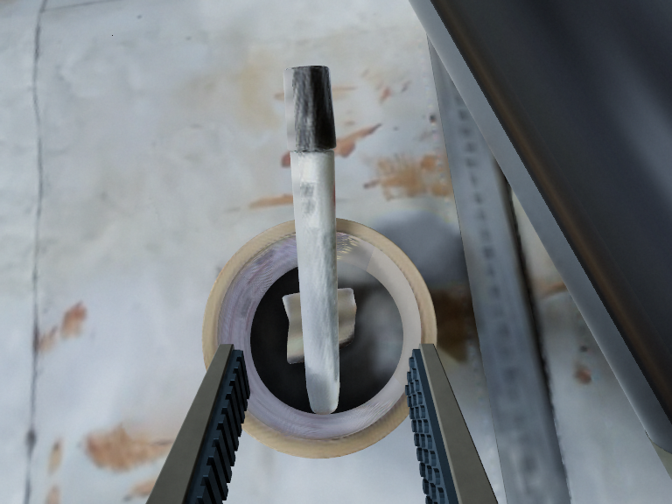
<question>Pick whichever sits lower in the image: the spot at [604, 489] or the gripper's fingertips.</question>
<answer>In the image, the spot at [604, 489] appears lower than the gripper's fingertips.</answer>
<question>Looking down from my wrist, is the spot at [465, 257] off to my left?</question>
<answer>No.</answer>
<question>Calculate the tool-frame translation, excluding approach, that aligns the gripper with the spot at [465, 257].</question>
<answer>It's 6.8cm to the right and 1.2cm down.</answer>
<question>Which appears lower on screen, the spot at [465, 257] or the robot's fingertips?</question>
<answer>In the frame, the robot's fingertips appear lower than the spot at [465, 257].</answer>
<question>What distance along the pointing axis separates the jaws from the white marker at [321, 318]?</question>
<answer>It's 3.1cm.</answer>
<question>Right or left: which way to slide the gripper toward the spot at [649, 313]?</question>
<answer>My answer: right.</answer>
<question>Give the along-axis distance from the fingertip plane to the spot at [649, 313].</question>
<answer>About 0.8cm.</answer>
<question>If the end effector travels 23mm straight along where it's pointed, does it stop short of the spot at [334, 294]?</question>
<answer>Yes.</answer>
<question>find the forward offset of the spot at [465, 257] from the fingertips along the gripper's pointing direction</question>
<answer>8.1cm.</answer>
